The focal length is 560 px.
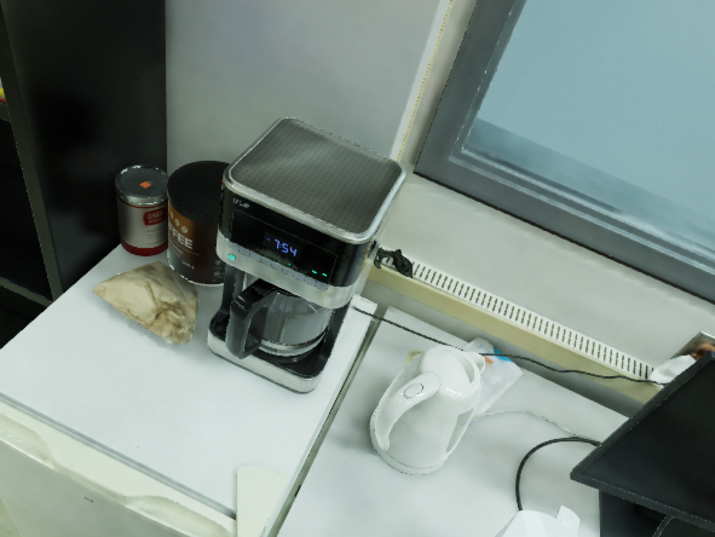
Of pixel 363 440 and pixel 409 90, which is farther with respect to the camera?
pixel 363 440

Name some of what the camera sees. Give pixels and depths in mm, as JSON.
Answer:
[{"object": "coffee machine", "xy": [315, 247], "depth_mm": 693}, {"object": "brown paper bag", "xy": [156, 302], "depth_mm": 910}, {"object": "white electric kettle", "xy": [436, 426], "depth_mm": 901}]

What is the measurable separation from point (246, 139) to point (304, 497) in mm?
642

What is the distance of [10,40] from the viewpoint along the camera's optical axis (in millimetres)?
656

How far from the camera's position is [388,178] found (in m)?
0.768

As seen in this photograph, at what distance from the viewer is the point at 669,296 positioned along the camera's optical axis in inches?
40.91

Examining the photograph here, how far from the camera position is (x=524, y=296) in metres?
1.162

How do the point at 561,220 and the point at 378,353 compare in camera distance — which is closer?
the point at 561,220

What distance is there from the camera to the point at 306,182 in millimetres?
718

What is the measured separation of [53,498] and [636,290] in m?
1.070

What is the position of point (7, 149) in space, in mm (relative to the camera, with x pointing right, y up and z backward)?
(-785, 267, -1263)

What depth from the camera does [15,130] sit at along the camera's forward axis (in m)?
0.748

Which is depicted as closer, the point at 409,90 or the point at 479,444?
the point at 409,90

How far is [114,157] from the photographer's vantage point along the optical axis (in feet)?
3.100

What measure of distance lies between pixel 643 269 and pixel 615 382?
269mm

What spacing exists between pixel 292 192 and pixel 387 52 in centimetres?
29.4

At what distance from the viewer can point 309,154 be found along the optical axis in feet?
2.495

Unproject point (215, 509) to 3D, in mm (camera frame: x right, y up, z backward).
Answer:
(-197, -336, -773)
